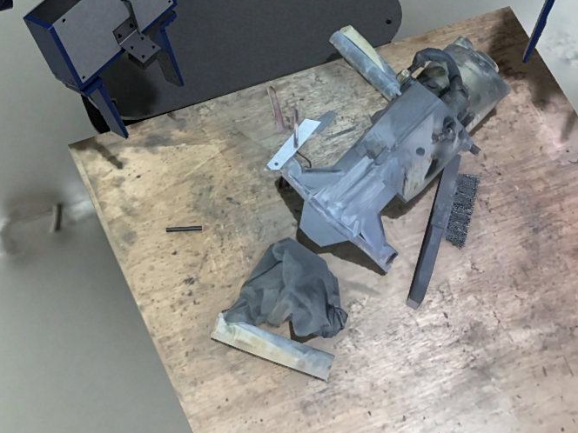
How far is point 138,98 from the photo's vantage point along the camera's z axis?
4.501ft

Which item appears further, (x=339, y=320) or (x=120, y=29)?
(x=339, y=320)

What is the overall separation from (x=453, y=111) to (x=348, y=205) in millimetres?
174

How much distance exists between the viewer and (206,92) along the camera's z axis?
1.388 meters

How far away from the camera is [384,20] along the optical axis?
1.477 meters

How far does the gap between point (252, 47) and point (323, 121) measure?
23.9 cm

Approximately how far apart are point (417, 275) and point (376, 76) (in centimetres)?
29.0

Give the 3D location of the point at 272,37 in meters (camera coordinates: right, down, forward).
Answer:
(-0.025, -0.274, 1.442)

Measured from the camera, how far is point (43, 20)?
929 millimetres

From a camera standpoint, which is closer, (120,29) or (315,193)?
(120,29)

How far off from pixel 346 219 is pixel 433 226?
0.148 meters

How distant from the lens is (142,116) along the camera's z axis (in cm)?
136.3

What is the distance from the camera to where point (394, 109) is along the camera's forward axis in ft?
3.583

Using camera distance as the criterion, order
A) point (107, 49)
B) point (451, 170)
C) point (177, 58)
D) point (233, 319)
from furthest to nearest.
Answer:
1. point (177, 58)
2. point (451, 170)
3. point (233, 319)
4. point (107, 49)

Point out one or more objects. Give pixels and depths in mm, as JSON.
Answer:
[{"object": "white flat blade", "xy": [285, 150], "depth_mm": 1230}, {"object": "grey rag cloth", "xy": [307, 297], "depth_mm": 1111}, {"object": "wire brush", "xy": [452, 196], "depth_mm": 1224}, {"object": "grey housing", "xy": [350, 185], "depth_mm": 1092}]

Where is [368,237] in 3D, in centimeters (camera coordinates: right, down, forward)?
(9.6, 2.6, 111.8)

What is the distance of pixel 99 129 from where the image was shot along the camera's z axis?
56.63 inches

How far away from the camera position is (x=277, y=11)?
146.4 cm
